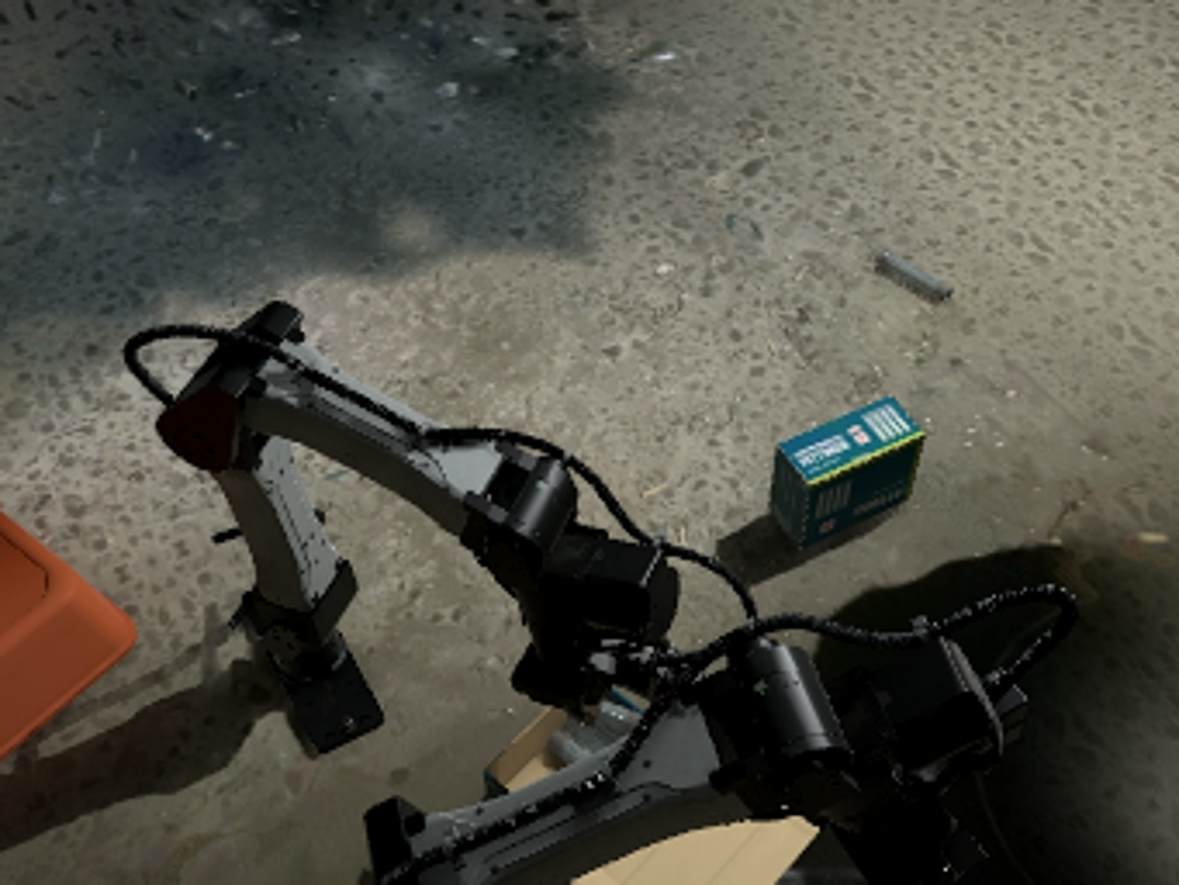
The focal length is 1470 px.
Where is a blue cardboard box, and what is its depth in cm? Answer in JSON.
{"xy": [876, 478], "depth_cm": 147.5}
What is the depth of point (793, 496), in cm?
146.1
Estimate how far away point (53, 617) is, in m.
1.33
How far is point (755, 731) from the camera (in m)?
0.78
